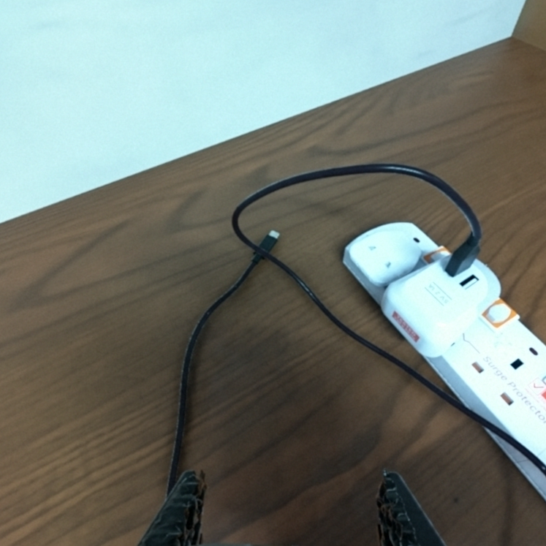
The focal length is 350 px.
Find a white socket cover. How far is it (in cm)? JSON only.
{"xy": [378, 263], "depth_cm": 26.0}
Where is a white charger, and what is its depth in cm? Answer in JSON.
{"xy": [445, 307], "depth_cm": 20.7}
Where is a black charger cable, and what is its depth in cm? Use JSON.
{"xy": [490, 425], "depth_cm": 19.9}
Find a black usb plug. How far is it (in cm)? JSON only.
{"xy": [460, 263], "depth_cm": 20.3}
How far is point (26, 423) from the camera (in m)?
0.235
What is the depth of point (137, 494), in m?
0.210
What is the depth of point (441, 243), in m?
0.305
